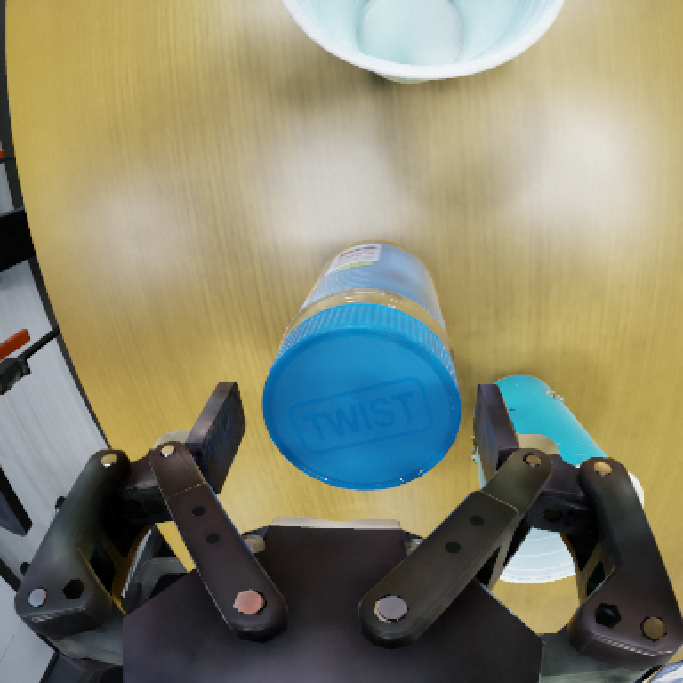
Q: Quick one: in the hand's frame, is the spot at (623, 52) up or down from the tool line, and how far?
A: That's 6.4 in up, gripper frame.
Q: Under 20 in from my fingertips to the spot at (669, 523)? Yes or no?
A: yes
Q: Determine the left-right offset of the spot at (623, 52) from the fingertips.
A: From here, 6.1 in right.
Q: Looking down the gripper's axis, how far ahead of the tips is the spot at (623, 52)?
A: I'd say 4.6 in.
